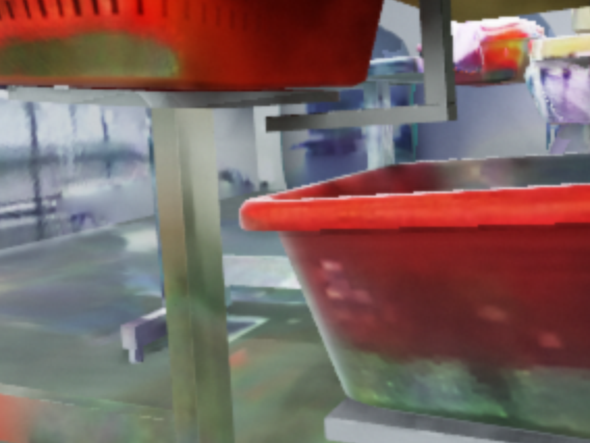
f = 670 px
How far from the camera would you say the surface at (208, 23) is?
about 41.0 centimeters
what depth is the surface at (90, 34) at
about 39.3 centimeters
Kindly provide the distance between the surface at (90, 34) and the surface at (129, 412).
about 72.3 centimeters
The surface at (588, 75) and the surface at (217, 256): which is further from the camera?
the surface at (588, 75)
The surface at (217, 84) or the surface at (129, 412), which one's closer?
the surface at (217, 84)
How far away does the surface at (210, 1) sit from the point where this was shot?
about 40.6 centimeters
